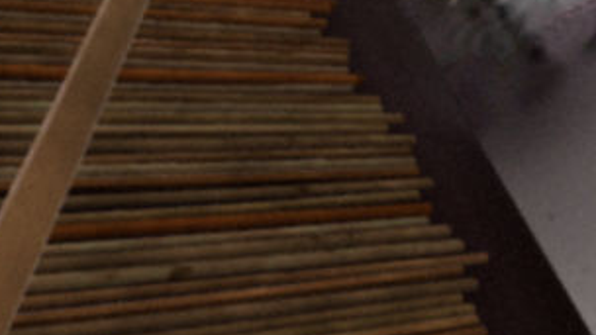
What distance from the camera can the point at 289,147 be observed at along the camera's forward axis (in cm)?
23.2

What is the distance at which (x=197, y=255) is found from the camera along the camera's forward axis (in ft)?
0.63

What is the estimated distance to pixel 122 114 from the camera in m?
0.21

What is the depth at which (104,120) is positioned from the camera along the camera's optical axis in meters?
0.20

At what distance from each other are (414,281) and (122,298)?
84 millimetres

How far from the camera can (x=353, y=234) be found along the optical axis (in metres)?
0.22

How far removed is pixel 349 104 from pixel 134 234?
9.4 centimetres

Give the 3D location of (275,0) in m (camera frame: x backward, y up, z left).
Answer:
(-0.274, 0.058, 0.008)

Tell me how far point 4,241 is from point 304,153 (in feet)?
0.60

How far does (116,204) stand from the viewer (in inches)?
7.57

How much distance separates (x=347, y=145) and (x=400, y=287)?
4.8cm

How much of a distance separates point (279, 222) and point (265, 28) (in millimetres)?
78

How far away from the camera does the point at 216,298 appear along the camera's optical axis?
18.8cm

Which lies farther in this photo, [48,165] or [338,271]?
[338,271]

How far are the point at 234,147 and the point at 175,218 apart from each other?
34 millimetres

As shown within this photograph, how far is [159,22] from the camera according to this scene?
239 mm

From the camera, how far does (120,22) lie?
6.8 cm

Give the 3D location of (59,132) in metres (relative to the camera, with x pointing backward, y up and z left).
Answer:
(-0.058, 0.003, 0.018)

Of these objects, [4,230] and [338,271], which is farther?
[338,271]

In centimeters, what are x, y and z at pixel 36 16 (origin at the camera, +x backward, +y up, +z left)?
(-21.7, 4.3, 7.5)
